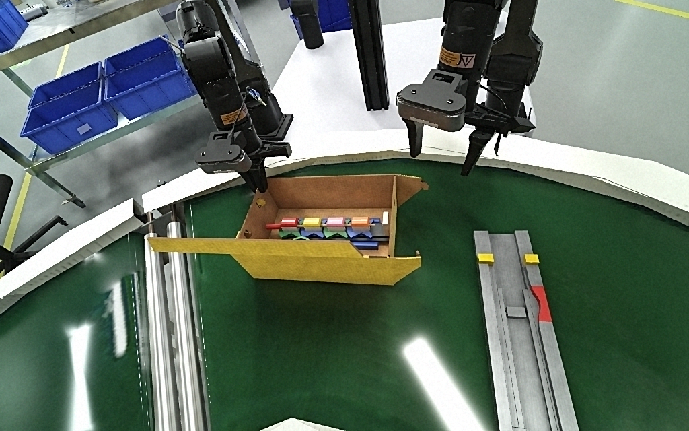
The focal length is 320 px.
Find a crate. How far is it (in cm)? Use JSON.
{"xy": [171, 73], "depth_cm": 192.8}
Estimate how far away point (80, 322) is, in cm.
62.4
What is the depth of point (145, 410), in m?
0.502
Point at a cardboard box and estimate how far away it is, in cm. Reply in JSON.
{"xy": [364, 194], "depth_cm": 61.8}
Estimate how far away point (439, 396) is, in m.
0.432
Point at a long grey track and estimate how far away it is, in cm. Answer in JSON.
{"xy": [500, 260], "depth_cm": 52.4}
